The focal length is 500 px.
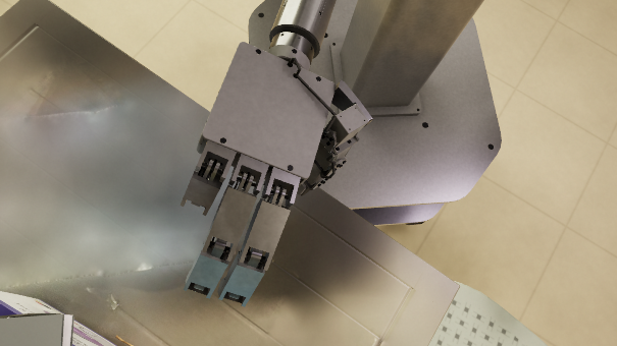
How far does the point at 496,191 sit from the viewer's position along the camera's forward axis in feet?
4.802

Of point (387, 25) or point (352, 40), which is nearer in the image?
point (387, 25)

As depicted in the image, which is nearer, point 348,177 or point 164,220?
point 164,220

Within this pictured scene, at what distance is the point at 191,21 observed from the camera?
4.973 ft

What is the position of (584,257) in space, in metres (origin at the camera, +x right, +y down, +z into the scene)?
(0.794, 0.245, 1.432)

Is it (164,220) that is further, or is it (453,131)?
(453,131)

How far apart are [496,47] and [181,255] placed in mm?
1373

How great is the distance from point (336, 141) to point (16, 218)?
42.0cm

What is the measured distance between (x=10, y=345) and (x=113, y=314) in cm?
18.9

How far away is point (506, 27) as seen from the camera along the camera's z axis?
1661 millimetres

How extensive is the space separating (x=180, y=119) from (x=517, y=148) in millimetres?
1172

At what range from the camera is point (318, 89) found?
44.8cm

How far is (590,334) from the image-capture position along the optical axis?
1363mm

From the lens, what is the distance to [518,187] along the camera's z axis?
1.477 metres

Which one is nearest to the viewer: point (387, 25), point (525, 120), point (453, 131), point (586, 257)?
point (387, 25)

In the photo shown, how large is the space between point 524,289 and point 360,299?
36.84 inches

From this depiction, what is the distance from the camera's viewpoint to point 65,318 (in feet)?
1.400

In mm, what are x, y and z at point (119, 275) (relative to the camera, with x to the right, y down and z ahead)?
(-228, 124, 601)

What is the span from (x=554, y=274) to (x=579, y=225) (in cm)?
17.8

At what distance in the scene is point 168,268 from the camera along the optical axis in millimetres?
610

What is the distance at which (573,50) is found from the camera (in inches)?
65.62

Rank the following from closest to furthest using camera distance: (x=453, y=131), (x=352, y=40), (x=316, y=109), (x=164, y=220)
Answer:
(x=316, y=109), (x=164, y=220), (x=352, y=40), (x=453, y=131)

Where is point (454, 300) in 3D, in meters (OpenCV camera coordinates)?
(0.251, 0.220, 0.856)
